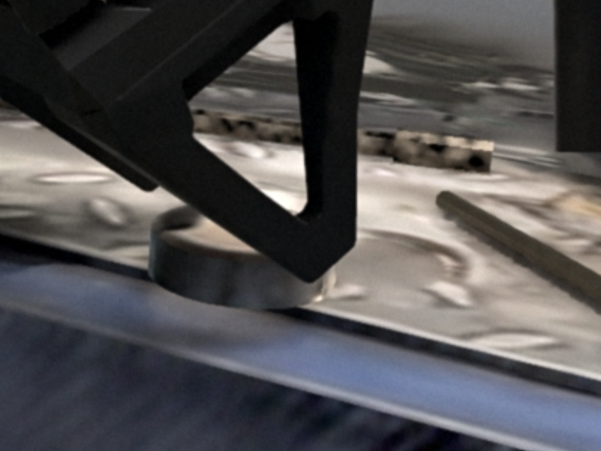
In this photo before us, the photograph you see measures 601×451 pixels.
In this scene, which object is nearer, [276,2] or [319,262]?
[276,2]

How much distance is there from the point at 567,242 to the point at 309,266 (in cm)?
11.5

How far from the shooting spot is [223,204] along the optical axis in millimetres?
273

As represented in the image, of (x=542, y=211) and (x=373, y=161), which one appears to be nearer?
(x=542, y=211)

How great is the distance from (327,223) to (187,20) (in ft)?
0.23

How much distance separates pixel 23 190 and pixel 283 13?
0.15m

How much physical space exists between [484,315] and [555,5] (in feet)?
0.50

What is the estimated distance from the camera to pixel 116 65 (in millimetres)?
237

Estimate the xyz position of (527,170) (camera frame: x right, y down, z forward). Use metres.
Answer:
(0.072, -0.018, 0.461)

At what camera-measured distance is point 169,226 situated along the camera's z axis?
328 millimetres

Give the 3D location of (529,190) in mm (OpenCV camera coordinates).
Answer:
(69, -11, 438)

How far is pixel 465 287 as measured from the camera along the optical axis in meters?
0.35

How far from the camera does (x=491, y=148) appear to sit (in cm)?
44.7

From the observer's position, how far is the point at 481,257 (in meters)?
0.37

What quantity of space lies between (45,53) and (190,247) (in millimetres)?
84

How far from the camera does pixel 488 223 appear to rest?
38.1cm

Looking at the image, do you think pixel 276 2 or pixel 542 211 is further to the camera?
pixel 542 211

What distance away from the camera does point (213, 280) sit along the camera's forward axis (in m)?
0.32

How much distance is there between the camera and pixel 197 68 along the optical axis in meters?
0.24

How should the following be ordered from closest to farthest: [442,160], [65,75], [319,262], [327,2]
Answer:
[65,75] < [327,2] < [319,262] < [442,160]

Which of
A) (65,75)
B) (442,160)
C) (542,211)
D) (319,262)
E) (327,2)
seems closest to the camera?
(65,75)

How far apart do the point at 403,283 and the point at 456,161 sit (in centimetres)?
11.0

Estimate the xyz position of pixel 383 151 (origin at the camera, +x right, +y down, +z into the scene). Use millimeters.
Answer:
(26, -23, 453)
